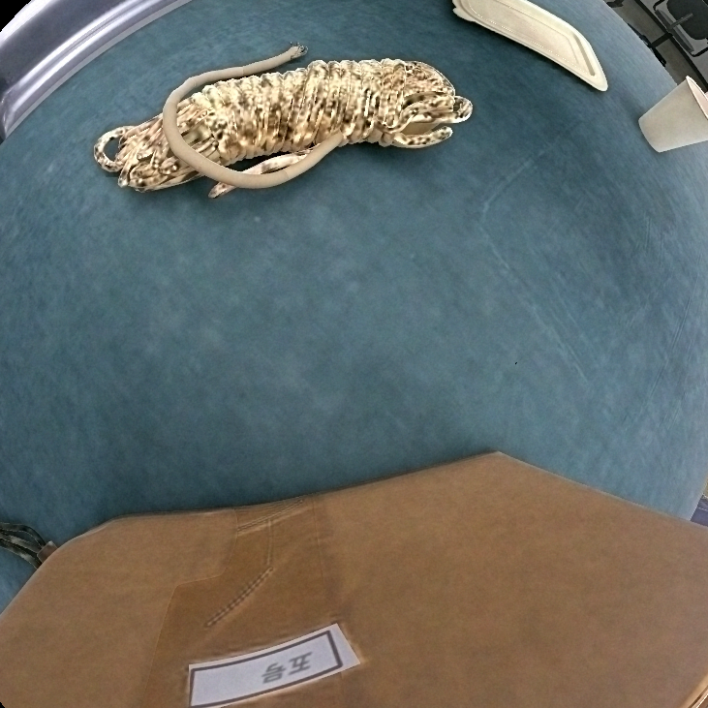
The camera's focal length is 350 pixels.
1. Looking at this photo, what's the depth of the spot at pixel (344,92)?
The camera is 0.124 metres from the spot at pixel (344,92).
2. Looking at this photo, what's the depth of the white round cup at (666,131)?
The camera is 0.202 metres from the white round cup at (666,131).
3. Looking at this photo, what's the depth of the black cable at (35,535)?
The camera is 0.122 metres from the black cable at (35,535).
4. Looking at this photo, what's the depth of the spot at pixel (260,525)?
The camera is 0.129 metres from the spot at pixel (260,525).
5. Looking at this photo, what's the depth of the spot at pixel (198,320)?
The camera is 0.151 metres from the spot at pixel (198,320).
